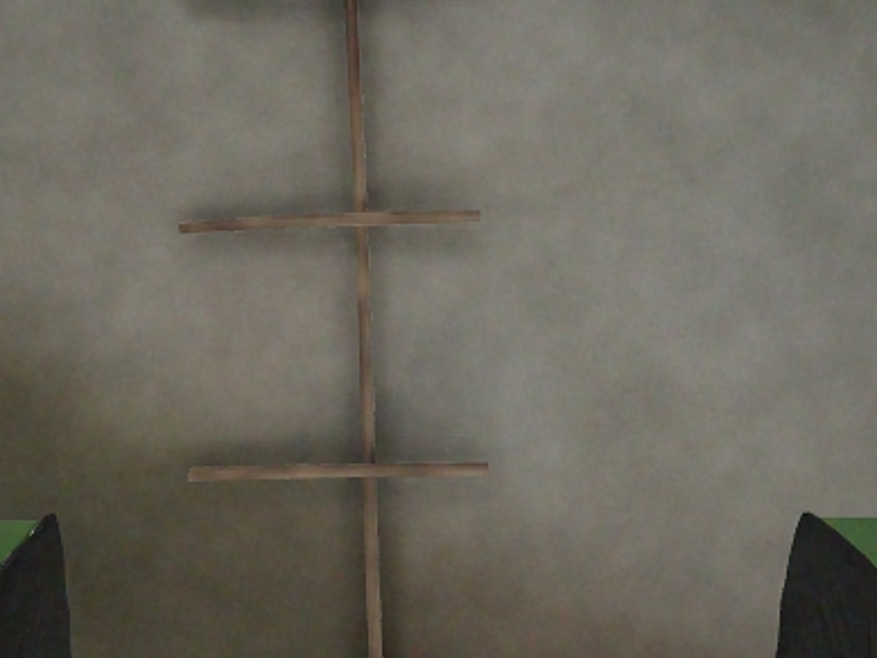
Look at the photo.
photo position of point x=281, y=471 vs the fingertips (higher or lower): Higher
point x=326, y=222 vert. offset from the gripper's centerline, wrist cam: Up by 26 mm
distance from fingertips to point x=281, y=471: 91 mm
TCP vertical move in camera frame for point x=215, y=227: Up
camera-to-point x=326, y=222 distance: 153 mm
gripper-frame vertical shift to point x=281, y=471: Down by 30 mm
